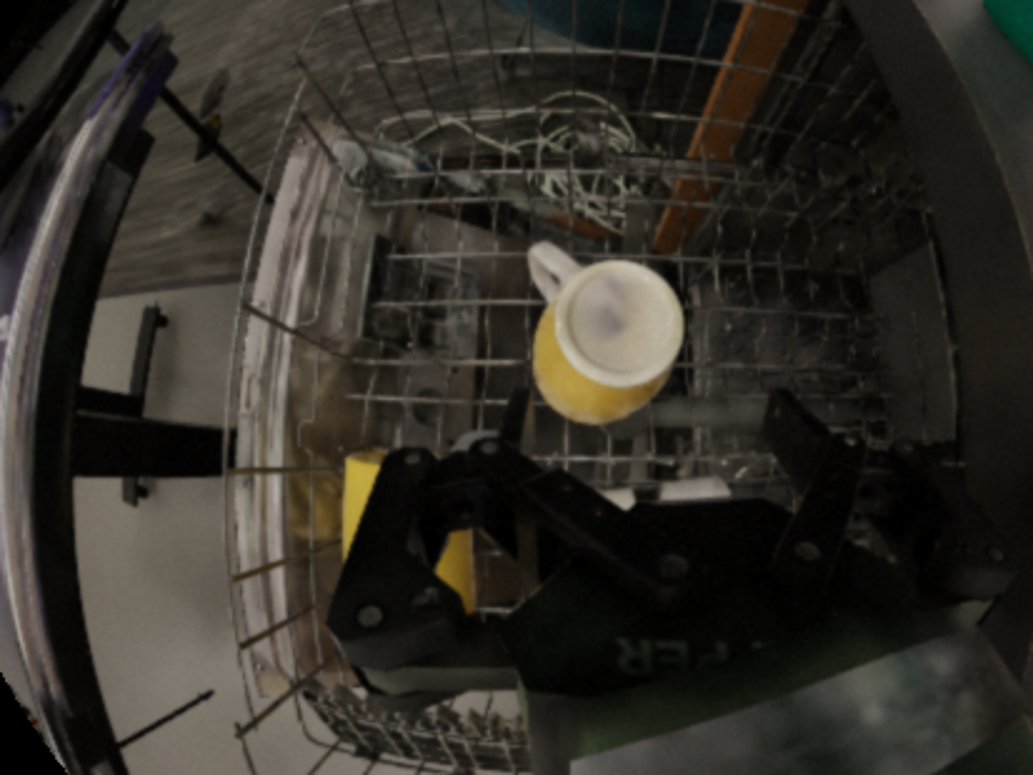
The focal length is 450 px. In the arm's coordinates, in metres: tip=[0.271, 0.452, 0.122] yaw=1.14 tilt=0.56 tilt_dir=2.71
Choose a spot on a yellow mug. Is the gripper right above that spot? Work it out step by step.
Yellow mug: pixel (609, 333)
Where the gripper would land: (623, 411)
Error right in the image ≈ -0.011 m
Error up in the image ≈ 0.034 m
Image right, in the arm's axes = (cos(yaw), sin(yaw)) = (cos(1.14), sin(1.14)) = (0.418, 0.909)
Image up, in the arm's axes = (-sin(yaw), cos(yaw)) = (-0.909, 0.418)
Move = error right × image right + error up × image up = -0.011 × (0.418, 0.909) + 0.034 × (-0.909, 0.418) = (-0.036, 0.004) m
Target = tip + move = (0.271, 0.452) + (-0.036, 0.004) = (0.235, 0.456) m
Distance to move = √((-0.036)² + 0.004²) = 0.036 m
Lined up (within 0.02 m)? 0.036 ≥ 0.02, so no
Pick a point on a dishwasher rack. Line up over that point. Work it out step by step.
Dishwasher rack: pixel (911, 301)
Where the gripper would land: (623, 411)
Error right in the image ≈ 0.257 m
Error up in the image ≈ 0.090 m
Image right, in the arm's axes = (cos(yaw), sin(yaw)) = (cos(1.14), sin(1.14)) = (0.418, 0.909)
Image up, in the arm's axes = (-sin(yaw), cos(yaw)) = (-0.909, 0.418)
Move = error right × image right + error up × image up = 0.257 × (0.418, 0.909) + 0.090 × (-0.909, 0.418) = (0.026, 0.271) m
Target = tip + move = (0.271, 0.452) + (0.026, 0.271) = (0.297, 0.723) m
Distance to move = √(0.026² + 0.271²) = 0.272 m
Lined up before the move (within 0.02 m)? 0.272 ≥ 0.02, so no
